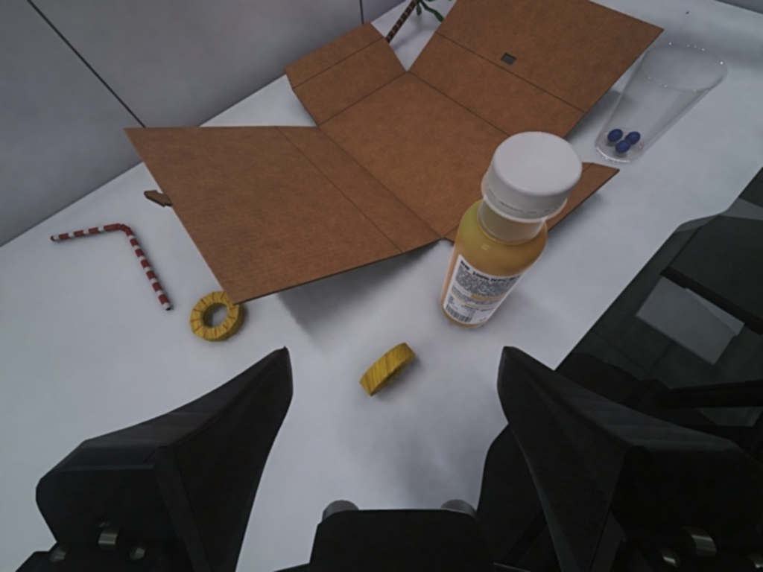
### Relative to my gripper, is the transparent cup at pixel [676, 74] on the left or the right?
Right

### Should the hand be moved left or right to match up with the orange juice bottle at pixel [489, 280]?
Right

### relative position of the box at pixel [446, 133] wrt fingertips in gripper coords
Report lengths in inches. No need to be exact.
Right by 3 inches / up by 6 inches / forward by 13 inches

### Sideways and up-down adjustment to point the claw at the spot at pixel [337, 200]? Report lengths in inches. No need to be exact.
Left by 2 inches / up by 2 inches

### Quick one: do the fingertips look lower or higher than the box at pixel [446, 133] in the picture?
Lower

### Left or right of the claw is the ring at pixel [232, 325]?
Left

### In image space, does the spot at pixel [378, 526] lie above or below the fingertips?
Below

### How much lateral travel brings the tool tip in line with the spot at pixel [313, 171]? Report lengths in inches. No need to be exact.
Left by 4 inches

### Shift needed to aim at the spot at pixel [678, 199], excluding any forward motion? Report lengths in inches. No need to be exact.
Right by 13 inches / up by 2 inches

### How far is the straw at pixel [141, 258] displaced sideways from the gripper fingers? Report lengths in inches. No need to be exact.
Left by 12 inches

